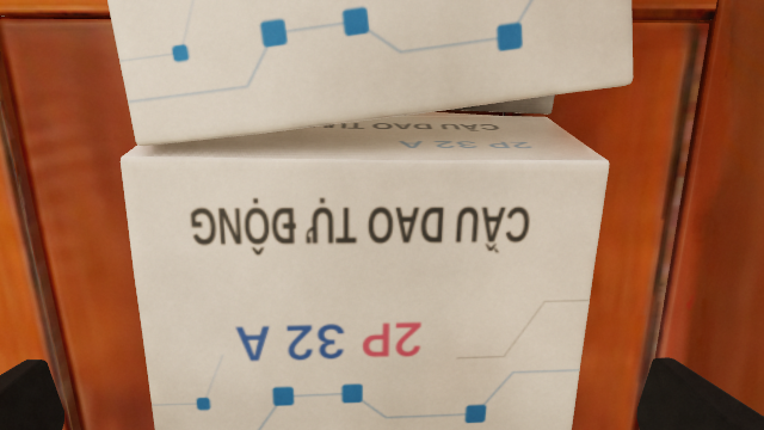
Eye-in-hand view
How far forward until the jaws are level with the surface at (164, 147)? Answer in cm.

1.6 cm

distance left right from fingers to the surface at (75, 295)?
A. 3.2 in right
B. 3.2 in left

B.

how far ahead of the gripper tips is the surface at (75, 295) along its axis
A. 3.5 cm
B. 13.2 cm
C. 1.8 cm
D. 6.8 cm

D.

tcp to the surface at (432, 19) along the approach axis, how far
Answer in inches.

0.5 in

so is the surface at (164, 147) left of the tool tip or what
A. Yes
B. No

A.

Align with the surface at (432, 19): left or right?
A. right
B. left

A.

